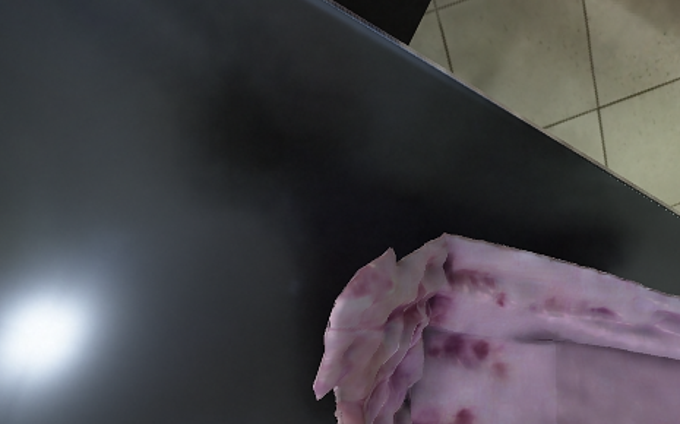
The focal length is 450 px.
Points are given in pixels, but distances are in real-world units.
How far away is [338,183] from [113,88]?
0.119 metres

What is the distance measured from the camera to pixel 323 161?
244mm

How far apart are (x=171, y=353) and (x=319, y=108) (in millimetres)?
164

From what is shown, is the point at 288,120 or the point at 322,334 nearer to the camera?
the point at 288,120

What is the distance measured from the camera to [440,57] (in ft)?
4.110

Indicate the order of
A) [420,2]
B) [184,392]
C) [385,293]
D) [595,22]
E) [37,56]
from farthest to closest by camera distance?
[595,22] > [420,2] > [184,392] > [37,56] > [385,293]

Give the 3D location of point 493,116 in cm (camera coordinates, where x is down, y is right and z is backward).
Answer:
(-5.4, 8.8, -25.0)

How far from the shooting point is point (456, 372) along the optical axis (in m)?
0.231

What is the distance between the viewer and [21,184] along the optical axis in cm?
22.8

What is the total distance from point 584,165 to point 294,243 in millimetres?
181

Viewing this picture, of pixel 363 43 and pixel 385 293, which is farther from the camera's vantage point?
pixel 363 43

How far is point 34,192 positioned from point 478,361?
0.790ft

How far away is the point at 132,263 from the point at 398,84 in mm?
172

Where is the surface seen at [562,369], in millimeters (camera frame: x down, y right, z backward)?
(83, 117, -231)

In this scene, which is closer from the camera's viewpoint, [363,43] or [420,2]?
[363,43]

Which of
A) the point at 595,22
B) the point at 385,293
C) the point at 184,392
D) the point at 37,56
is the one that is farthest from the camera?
the point at 595,22

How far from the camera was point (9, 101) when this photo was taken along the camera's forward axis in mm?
216

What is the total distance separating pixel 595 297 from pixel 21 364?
0.311 metres

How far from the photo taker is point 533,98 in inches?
51.96

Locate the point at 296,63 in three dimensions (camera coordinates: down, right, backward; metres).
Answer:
(-0.075, -0.021, -0.227)

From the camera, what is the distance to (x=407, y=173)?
0.253 meters

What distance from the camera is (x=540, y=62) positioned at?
50.81 inches

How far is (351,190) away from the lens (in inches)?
9.90
